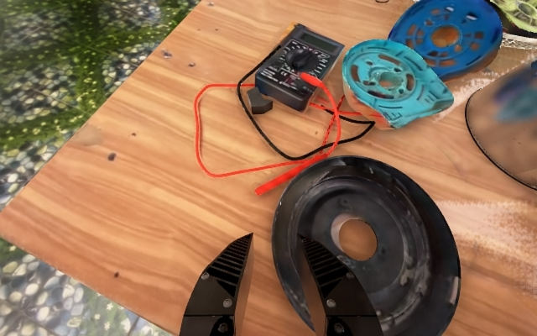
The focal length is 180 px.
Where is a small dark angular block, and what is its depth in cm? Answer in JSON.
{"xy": [263, 106], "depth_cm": 21.2}
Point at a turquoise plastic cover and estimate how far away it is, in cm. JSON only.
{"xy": [385, 74], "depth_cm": 22.4}
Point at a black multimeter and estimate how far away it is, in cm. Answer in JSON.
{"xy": [322, 55], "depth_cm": 23.4}
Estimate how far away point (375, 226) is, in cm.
16.2
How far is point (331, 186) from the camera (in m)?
0.186
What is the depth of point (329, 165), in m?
0.189
